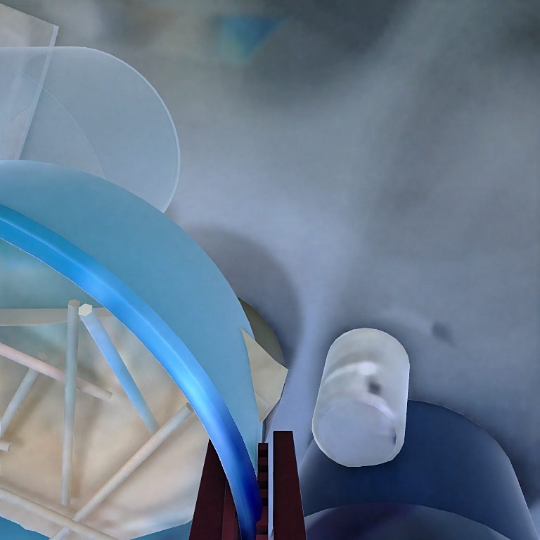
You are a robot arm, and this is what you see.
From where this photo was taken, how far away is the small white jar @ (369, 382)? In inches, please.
About 11 in from the camera.

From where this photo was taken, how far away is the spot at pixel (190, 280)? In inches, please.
About 5 in from the camera.

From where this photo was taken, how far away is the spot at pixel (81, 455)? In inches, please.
About 6 in from the camera.

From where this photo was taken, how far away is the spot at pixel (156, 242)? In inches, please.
About 5 in from the camera.

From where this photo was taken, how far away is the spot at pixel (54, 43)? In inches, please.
About 12 in from the camera.

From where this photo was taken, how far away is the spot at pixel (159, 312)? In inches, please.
About 4 in from the camera.

